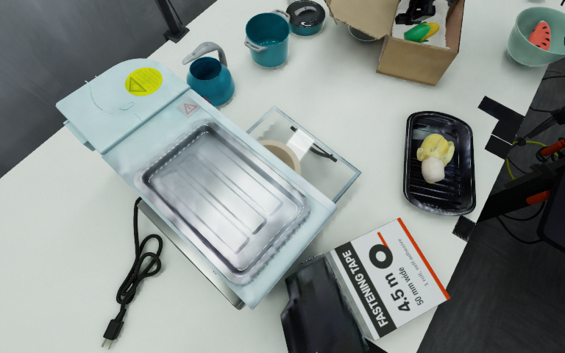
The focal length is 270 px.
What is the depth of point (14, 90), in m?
0.747
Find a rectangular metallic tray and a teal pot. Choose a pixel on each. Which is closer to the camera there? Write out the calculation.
Rectangular metallic tray: pixel (250, 214), depth ≈ 38.5 cm
Teal pot: pixel (261, 26), depth ≈ 73.7 cm
Depths: 38.5 < 73.7
Closer to the camera: rectangular metallic tray
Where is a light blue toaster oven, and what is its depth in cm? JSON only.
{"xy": [114, 109], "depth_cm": 43.7}
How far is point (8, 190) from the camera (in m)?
0.605
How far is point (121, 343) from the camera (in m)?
0.497
